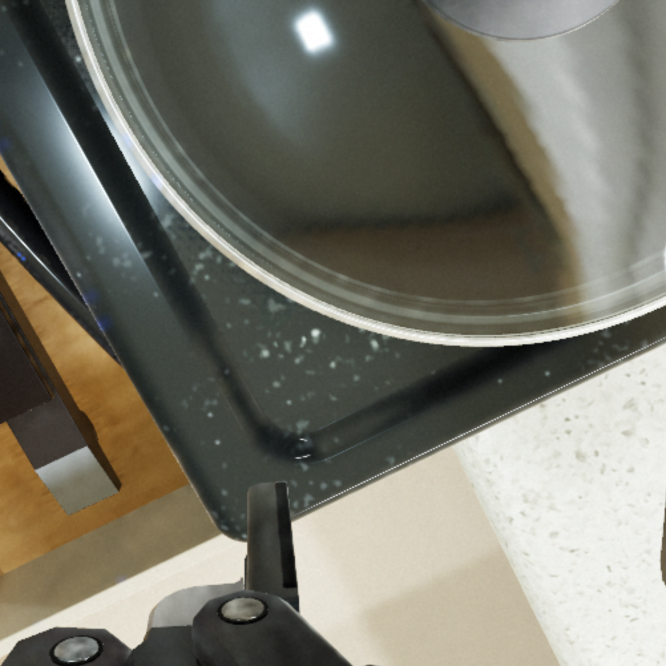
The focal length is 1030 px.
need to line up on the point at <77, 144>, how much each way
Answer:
Left by 94 mm / up by 47 mm
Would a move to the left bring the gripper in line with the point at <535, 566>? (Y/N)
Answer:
N
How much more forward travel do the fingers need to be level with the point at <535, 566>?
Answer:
Approximately 229 mm
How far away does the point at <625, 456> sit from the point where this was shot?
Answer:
Approximately 416 mm
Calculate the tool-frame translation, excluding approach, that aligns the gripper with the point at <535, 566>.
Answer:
Right by 76 mm / down by 130 mm
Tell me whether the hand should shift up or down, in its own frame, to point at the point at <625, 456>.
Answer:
Down
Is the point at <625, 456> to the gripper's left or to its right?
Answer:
Right
